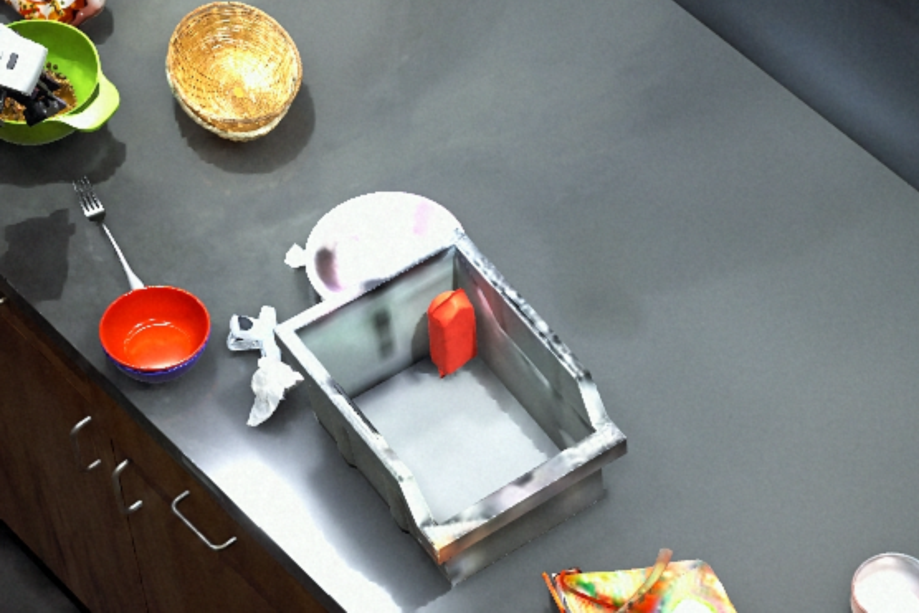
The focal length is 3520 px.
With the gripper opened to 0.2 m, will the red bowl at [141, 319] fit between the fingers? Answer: yep
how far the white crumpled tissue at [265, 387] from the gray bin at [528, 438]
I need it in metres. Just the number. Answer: 0.33
